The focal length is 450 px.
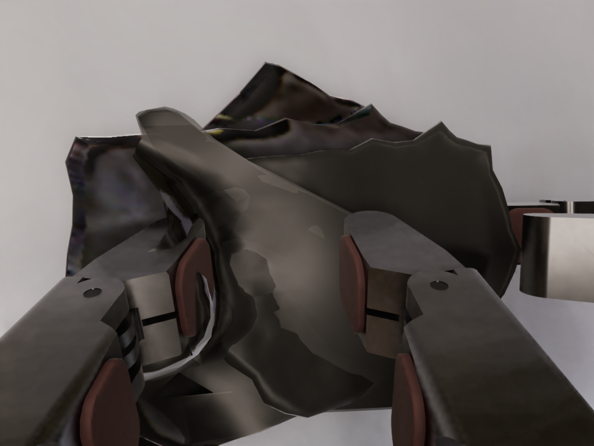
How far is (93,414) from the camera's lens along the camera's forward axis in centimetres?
9.4

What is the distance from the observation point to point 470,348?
10.2cm

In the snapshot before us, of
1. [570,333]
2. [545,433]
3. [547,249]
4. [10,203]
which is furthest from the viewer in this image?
[570,333]

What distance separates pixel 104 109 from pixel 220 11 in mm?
88

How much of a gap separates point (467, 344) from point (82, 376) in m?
0.086

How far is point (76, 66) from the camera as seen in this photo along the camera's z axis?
249mm

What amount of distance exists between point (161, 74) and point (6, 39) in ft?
0.261

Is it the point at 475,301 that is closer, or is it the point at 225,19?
the point at 475,301

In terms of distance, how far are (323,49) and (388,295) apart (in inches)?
7.53

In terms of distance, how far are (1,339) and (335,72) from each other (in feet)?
0.767

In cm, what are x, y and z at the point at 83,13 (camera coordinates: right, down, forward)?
(-11.7, -11.5, 24.7)

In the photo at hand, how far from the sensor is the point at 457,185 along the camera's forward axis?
0.217 metres

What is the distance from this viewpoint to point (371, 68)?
0.949ft

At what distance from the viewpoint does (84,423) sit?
0.093m

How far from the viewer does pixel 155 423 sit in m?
0.196

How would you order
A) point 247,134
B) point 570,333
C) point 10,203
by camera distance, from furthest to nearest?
point 570,333, point 10,203, point 247,134

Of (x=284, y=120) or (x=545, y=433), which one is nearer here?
(x=545, y=433)

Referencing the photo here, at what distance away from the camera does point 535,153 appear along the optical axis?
12.73 inches

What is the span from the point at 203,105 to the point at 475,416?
22.8 cm

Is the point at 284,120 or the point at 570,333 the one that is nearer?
the point at 284,120

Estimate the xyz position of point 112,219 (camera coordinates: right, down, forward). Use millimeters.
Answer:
(-79, -2, 195)

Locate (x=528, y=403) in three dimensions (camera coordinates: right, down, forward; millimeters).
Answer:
(45, 35, 87)

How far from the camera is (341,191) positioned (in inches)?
7.95
